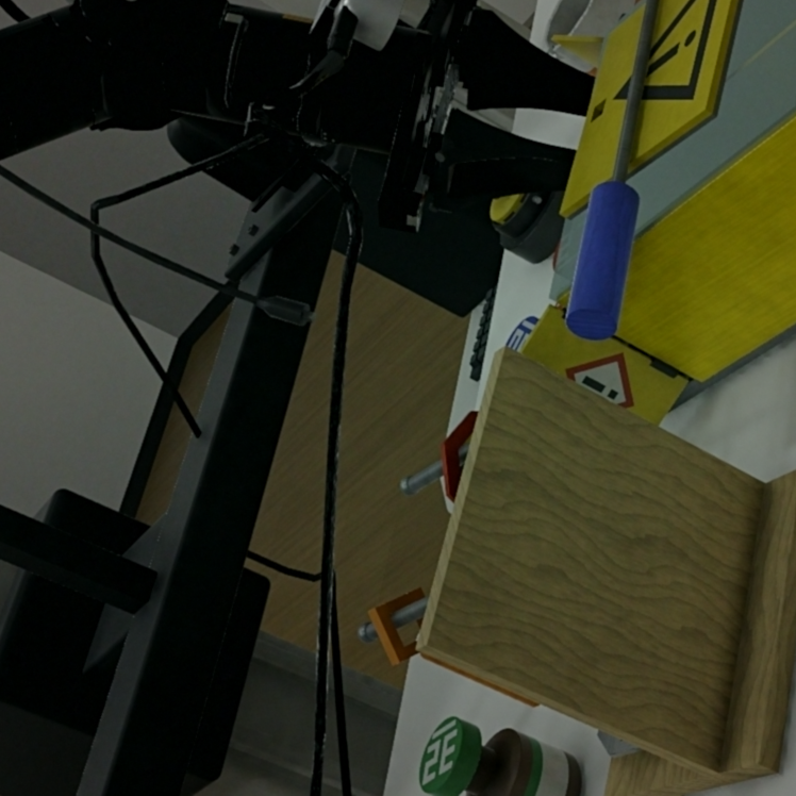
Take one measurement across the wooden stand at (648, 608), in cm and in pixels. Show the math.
Physical size ≈ 13.7 cm
Edge pixels: (448, 526), (793, 668)
Apparent size = √((793 − 448)² + (668 − 526)²) = 373 px
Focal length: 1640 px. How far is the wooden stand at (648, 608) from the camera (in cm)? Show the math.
Distance from the camera = focal length × physical size ÷ apparent size = 1640 × 13.7 ÷ 373 = 60.2 cm
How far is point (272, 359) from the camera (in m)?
1.167
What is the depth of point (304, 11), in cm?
186.5
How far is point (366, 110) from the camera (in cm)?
78.0
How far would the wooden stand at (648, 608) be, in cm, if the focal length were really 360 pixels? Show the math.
Distance from the camera = focal length × physical size ÷ apparent size = 360 × 13.7 ÷ 373 = 13.2 cm
